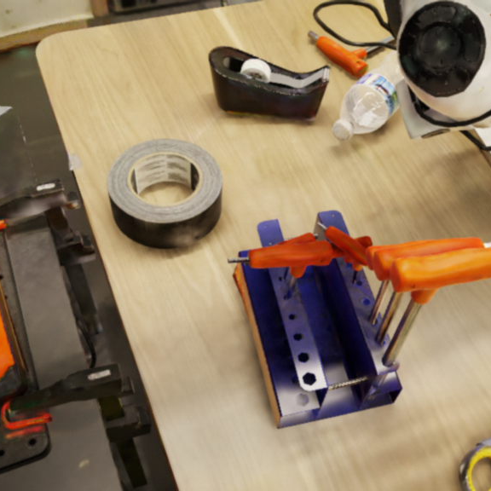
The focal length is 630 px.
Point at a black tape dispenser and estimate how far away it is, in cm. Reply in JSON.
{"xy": [292, 94], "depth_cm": 83.1}
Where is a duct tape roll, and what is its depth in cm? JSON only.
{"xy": [180, 215], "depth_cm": 68.8}
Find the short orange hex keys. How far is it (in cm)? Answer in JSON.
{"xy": [320, 248], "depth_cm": 55.1}
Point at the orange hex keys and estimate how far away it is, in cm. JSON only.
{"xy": [488, 262], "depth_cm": 44.6}
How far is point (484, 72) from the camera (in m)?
0.488
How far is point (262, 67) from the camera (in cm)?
82.7
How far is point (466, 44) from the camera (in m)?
0.478
